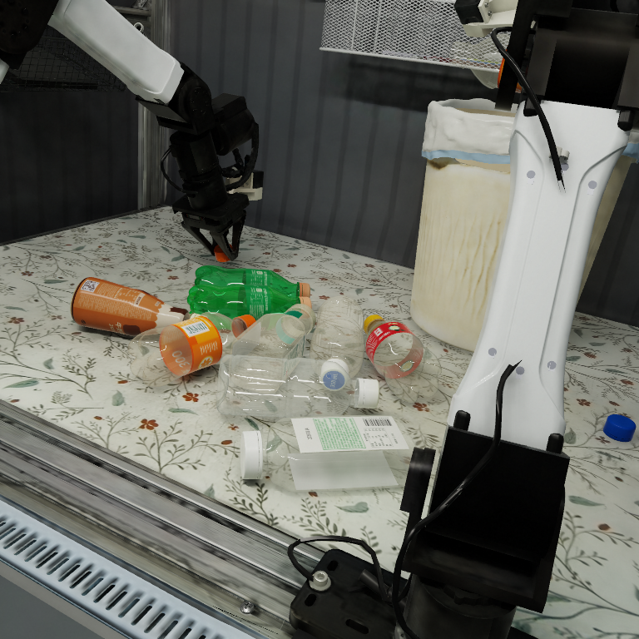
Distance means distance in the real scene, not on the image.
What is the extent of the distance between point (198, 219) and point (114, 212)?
0.50 meters

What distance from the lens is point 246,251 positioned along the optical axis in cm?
111.5

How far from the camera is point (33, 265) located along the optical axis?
94.3cm

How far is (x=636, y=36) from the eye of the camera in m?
0.34

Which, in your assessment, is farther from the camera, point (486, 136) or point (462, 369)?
point (462, 369)

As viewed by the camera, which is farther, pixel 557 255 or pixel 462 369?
pixel 462 369

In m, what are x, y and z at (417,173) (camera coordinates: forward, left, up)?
(1.121, -0.178, 0.266)

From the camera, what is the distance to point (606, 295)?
1029mm

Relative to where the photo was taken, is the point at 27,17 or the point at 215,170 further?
the point at 215,170

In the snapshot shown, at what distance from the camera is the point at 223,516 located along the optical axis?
50.0 cm

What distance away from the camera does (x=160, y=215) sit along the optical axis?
4.158 feet

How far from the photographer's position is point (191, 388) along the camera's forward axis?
0.67 metres

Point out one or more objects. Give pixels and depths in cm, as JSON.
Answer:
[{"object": "large clear plastic bottle", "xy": [319, 378], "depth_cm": 60.2}, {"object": "white mesh basket", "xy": [322, 49], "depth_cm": 99.3}, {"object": "brown plastic bottle", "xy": [133, 307], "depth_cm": 73.2}]

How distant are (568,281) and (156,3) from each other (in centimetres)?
114.4

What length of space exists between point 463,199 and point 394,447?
0.36 meters

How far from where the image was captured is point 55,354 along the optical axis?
2.307ft

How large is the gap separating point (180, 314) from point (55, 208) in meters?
0.59

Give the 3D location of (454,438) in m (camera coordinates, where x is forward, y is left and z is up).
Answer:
(0.344, -0.076, -0.067)
